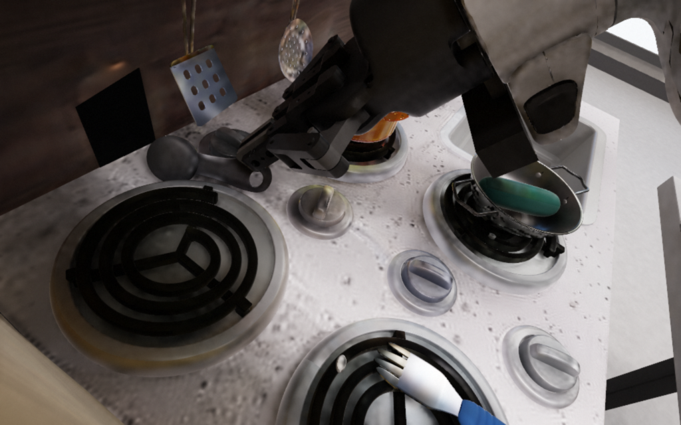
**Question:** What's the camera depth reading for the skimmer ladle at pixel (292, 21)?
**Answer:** The scene depth at the skimmer ladle at pixel (292, 21) is 0.264m.

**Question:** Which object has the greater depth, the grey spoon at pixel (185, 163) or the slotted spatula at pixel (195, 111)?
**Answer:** Given the grey spoon at pixel (185, 163) and the slotted spatula at pixel (195, 111), the farther one from the lens is the grey spoon.

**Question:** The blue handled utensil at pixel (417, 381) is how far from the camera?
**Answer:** The blue handled utensil at pixel (417, 381) sits 0.187m from the camera.

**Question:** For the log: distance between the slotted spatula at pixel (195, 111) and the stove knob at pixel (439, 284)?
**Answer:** Between the slotted spatula at pixel (195, 111) and the stove knob at pixel (439, 284), the distance is 0.201m.

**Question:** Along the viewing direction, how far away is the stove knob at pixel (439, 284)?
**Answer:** The depth of the stove knob at pixel (439, 284) is 0.248m.

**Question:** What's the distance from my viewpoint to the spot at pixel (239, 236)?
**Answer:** The spot at pixel (239, 236) appears at a camera distance of 0.233m.

